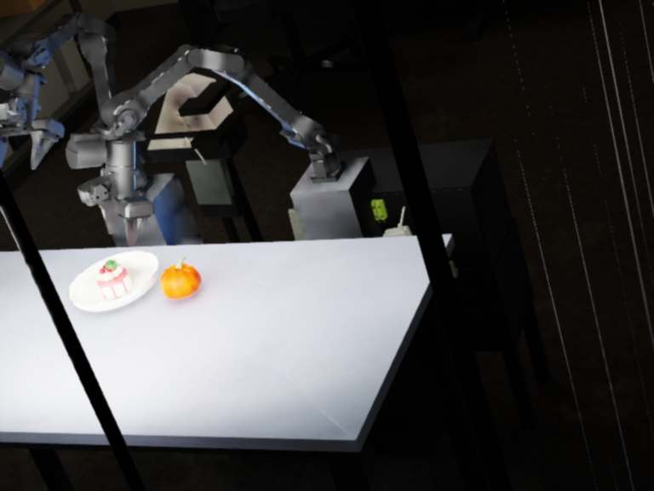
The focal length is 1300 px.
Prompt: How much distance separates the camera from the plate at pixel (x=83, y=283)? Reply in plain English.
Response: The plate at pixel (x=83, y=283) lies at roughly 2.69 m from the camera.

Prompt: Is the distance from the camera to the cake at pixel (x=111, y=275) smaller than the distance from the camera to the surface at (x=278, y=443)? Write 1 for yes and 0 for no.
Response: 0

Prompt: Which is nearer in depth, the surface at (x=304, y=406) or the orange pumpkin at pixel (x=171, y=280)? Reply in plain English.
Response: Checking the surface at (x=304, y=406) against the orange pumpkin at pixel (x=171, y=280), the one with less depth is the surface at (x=304, y=406).

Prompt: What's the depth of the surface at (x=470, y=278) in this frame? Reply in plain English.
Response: In camera coordinates, the surface at (x=470, y=278) has a depth of 2.90 m.

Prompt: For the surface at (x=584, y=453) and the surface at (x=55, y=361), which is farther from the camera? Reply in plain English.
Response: In terms of distance to the camera, between the surface at (x=584, y=453) and the surface at (x=55, y=361) the larger belongs to the surface at (x=584, y=453).

